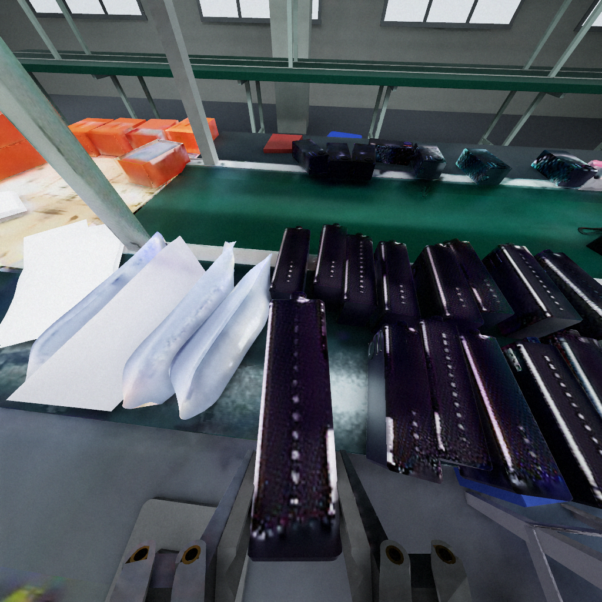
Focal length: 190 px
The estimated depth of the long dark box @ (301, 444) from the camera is 11.6 cm.
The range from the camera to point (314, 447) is 11.5 cm.
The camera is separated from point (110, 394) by 23.7 cm.
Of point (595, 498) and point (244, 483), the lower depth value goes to point (244, 483).
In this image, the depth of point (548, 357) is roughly 22.7 cm.
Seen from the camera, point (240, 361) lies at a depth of 26.6 cm.
